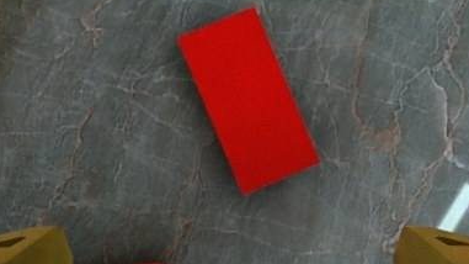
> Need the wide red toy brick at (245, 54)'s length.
64 millimetres
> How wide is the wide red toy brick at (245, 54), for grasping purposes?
31 millimetres
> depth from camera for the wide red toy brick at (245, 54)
155 millimetres
